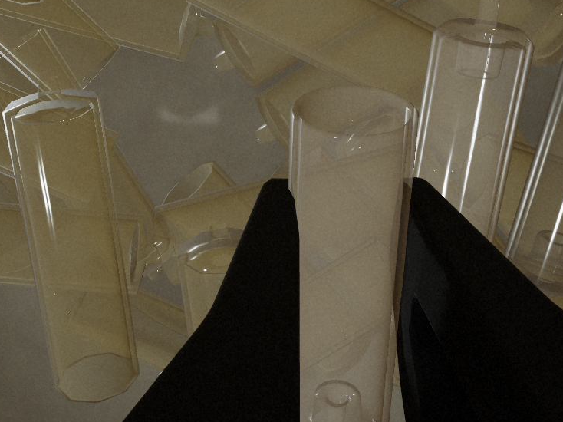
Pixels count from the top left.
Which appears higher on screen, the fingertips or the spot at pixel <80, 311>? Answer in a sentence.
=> The fingertips are higher in the image.
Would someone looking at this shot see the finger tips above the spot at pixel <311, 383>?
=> Yes.
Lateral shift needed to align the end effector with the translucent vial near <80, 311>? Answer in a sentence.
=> For the fingers to line up with the translucent vial near <80, 311>, the hand should shift 3.8 centimetres to the left.
